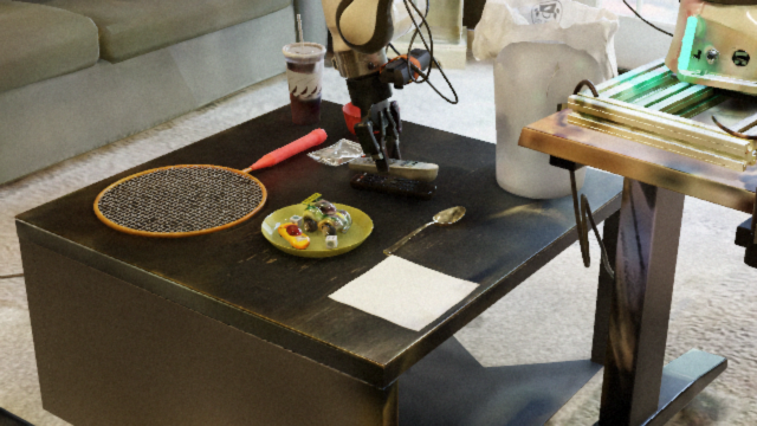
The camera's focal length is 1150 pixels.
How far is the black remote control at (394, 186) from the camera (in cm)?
211.5
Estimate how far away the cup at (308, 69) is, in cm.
236.4
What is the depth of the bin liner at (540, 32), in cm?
200.6
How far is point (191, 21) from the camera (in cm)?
337.1
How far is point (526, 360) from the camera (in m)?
2.293
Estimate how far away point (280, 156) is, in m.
2.186
